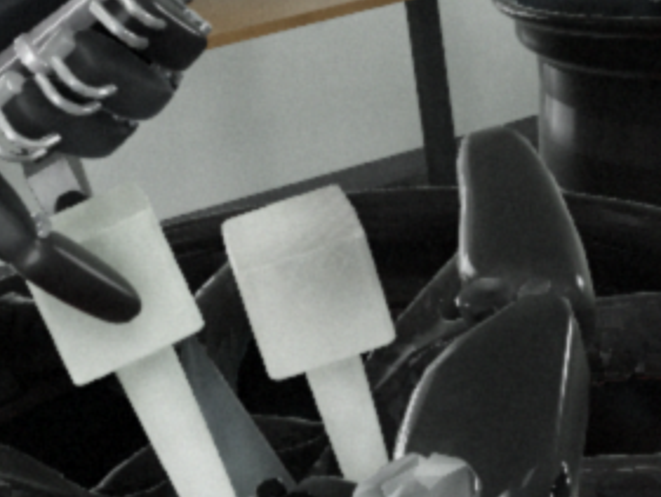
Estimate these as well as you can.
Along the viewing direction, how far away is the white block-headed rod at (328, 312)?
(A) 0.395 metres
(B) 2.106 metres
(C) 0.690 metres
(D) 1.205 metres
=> A
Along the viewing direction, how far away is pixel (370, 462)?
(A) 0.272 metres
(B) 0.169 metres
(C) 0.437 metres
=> C
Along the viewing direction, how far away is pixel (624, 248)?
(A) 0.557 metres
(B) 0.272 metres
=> A
